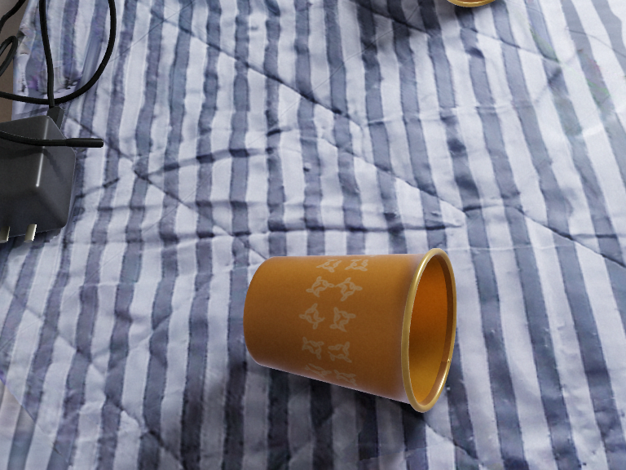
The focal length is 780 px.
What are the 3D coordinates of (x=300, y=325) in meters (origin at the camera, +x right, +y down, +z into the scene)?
(-0.005, 0.039, 0.336)

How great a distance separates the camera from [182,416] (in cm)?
38.5

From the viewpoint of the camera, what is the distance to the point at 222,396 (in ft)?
1.269

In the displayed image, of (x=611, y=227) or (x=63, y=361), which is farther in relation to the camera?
(x=63, y=361)

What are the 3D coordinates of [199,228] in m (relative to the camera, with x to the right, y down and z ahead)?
(-0.065, -0.003, 0.446)

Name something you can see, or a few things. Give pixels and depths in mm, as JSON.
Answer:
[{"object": "orange-brown paper cup", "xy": [322, 303], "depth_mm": 332}]

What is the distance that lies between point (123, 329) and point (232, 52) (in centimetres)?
20.8

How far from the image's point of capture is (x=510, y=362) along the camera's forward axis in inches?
14.20

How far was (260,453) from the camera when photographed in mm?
367

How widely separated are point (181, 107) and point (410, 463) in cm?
27.3

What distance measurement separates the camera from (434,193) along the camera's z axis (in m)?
0.425

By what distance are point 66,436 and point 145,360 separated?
0.173 ft

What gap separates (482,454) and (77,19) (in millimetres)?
424

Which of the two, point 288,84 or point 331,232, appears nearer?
point 331,232

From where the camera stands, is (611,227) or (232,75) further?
(232,75)

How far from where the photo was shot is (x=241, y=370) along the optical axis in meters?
0.392

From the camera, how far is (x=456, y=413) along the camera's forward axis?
0.355m

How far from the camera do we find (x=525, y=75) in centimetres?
45.9
